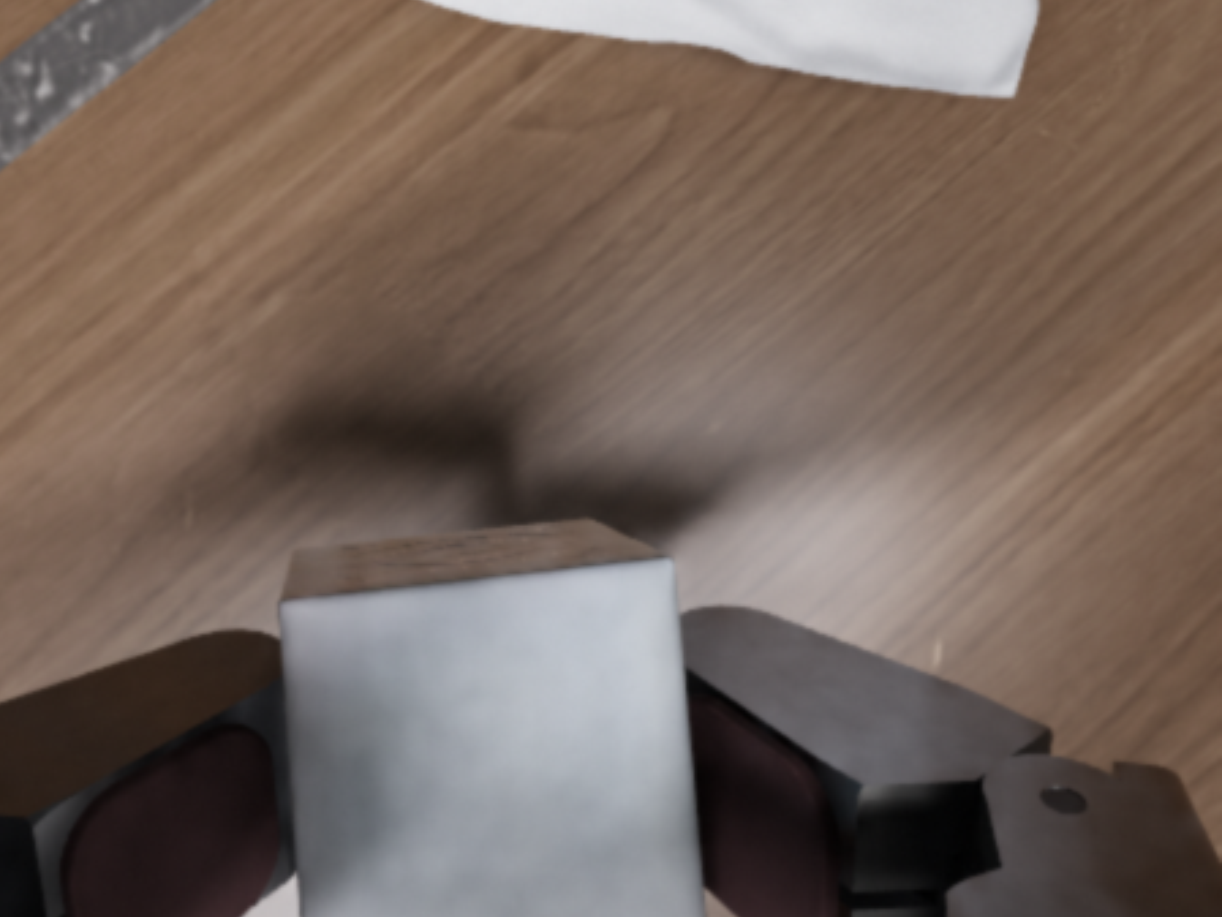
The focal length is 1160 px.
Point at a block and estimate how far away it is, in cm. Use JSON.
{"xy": [534, 648], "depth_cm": 15.3}
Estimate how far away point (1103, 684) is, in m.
0.28
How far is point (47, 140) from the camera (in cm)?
28.3
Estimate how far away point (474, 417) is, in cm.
28.0
